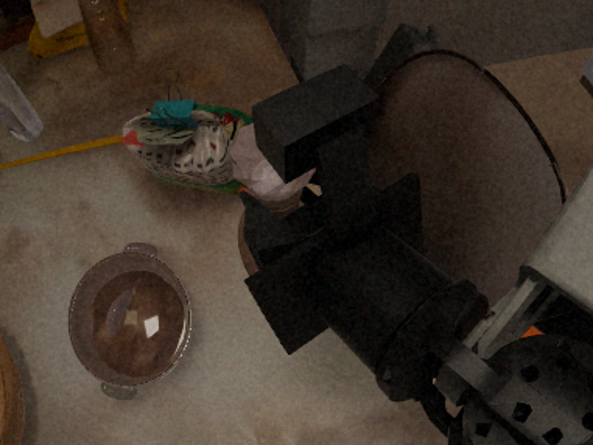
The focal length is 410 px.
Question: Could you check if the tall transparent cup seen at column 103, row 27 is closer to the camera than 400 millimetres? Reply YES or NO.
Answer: NO

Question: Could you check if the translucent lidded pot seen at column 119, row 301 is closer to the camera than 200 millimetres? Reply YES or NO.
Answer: NO

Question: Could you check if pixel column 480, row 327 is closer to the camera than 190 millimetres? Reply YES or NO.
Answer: YES

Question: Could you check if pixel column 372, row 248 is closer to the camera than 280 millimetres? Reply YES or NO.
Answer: YES

